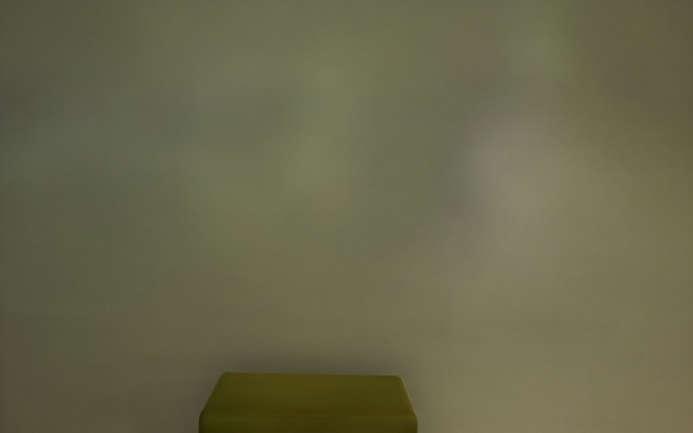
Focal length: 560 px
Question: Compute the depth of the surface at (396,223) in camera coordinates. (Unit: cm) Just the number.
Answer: 10.1

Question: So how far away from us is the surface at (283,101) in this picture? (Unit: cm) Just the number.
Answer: 9.8

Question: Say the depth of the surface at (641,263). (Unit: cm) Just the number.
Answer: 10.4

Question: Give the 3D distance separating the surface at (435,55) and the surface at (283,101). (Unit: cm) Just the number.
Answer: 2.8

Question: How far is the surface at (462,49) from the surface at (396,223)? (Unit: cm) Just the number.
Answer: 3.3

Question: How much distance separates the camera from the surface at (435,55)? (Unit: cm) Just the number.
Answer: 9.9

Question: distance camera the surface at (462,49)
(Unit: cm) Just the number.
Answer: 9.9

